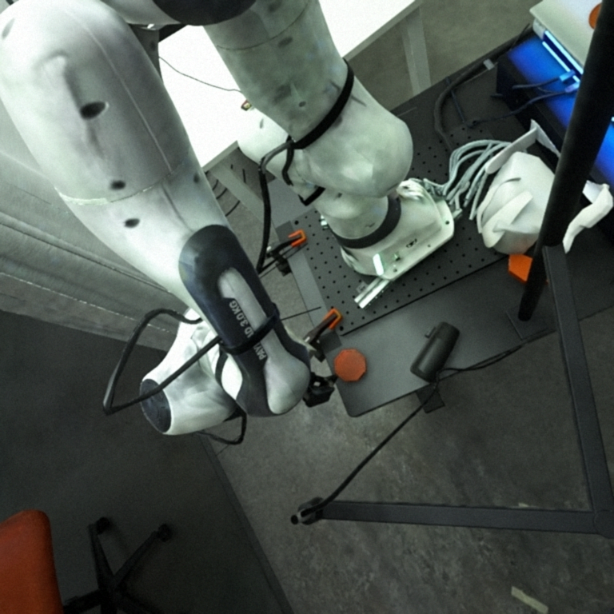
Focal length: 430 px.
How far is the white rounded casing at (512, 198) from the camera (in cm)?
74.0
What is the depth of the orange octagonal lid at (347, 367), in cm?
87.4
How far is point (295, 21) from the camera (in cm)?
38.4
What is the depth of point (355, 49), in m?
1.191
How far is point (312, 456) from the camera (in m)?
1.684
